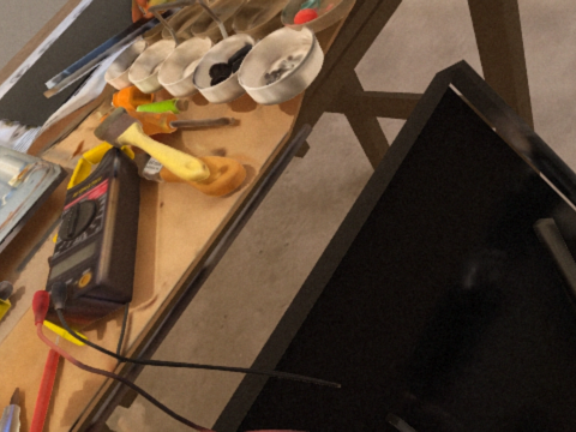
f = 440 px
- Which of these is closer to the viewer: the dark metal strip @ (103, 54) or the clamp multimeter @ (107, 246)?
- the clamp multimeter
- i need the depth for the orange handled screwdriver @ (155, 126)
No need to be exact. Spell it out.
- nineteen inches
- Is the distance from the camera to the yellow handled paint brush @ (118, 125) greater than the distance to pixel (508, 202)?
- no
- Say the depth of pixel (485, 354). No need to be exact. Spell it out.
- twenty-two inches
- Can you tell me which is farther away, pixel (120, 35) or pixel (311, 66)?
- pixel (120, 35)
